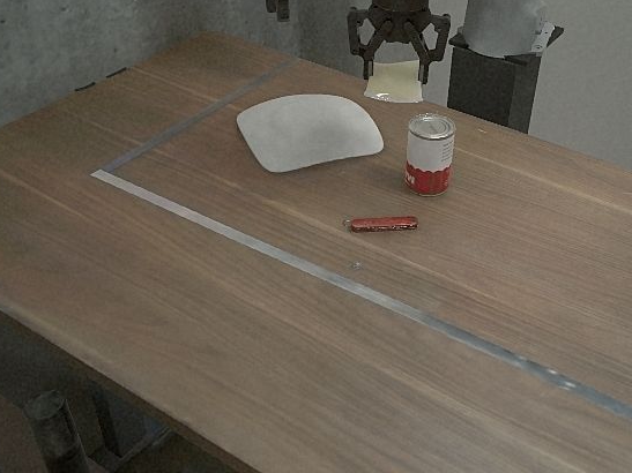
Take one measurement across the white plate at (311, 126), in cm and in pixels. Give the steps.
True size ≈ 20.7 cm
Opposite edges: (246, 141), (370, 117)
Size in pixels = √((370 - 246)² + (141 - 117)²) = 126 px
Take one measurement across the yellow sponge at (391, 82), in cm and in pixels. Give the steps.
True size ≈ 7.3 cm
Opposite edges: (367, 84), (419, 81)
Size in pixels = √((419 - 367)² + (84 - 81)²) = 52 px
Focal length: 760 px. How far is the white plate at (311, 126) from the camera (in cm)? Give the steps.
Distance = focal length × true size / size in pixels = 760 × 20.7 / 126 = 124.9 cm
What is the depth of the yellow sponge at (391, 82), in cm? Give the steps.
Distance = focal length × true size / size in pixels = 760 × 7.3 / 52 = 106.7 cm
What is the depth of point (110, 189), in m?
1.082
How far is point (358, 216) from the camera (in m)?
1.059
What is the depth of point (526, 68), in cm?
152.9
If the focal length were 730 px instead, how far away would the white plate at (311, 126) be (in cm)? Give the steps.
Distance = focal length × true size / size in pixels = 730 × 20.7 / 126 = 119.9 cm
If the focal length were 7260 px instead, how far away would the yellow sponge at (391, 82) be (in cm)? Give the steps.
Distance = focal length × true size / size in pixels = 7260 × 7.3 / 52 = 1019.2 cm
